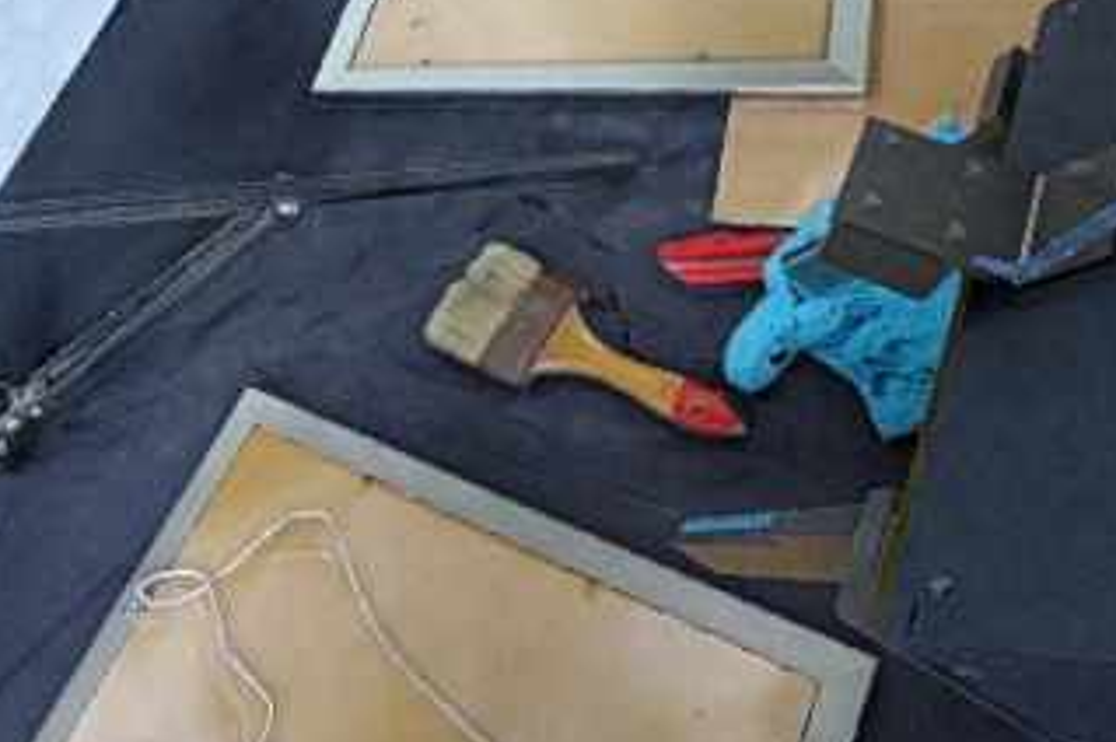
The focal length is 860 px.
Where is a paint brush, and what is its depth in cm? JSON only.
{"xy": [470, 323], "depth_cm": 52.8}
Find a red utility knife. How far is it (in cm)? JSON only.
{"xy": [736, 257], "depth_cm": 51.0}
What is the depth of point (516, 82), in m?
0.62
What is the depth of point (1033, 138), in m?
0.18
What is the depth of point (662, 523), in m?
0.46
